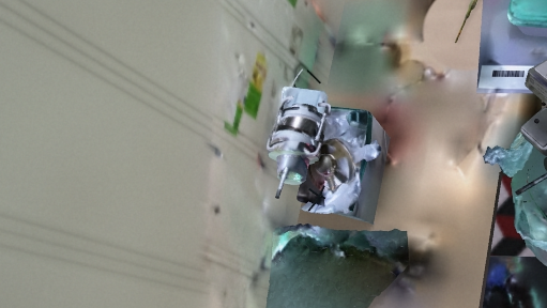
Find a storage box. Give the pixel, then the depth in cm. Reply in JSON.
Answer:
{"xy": [356, 136], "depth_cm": 110.8}

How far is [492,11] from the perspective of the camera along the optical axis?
3.942 ft

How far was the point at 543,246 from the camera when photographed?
873 millimetres

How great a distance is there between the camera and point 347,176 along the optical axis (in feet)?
3.541

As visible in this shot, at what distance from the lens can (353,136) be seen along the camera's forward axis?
1111 mm

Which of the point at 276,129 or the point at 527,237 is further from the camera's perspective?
the point at 276,129

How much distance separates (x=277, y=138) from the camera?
1062 mm

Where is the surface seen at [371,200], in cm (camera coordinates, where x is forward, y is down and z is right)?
(116.8, 7.9, 16.8)

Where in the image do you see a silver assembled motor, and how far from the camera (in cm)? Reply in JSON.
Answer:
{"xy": [301, 111], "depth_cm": 106.7}

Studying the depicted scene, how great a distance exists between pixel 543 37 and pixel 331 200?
0.447m

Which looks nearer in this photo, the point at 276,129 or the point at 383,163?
the point at 276,129

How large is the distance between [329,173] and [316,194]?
40 mm

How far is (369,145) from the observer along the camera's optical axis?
1.059m

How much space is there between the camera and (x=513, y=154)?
92.4 centimetres

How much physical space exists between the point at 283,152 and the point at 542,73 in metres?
0.433

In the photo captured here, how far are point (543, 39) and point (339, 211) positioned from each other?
0.448m

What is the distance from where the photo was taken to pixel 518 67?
1.150m

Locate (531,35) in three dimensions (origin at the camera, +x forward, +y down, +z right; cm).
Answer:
(115.6, -19.7, 43.1)
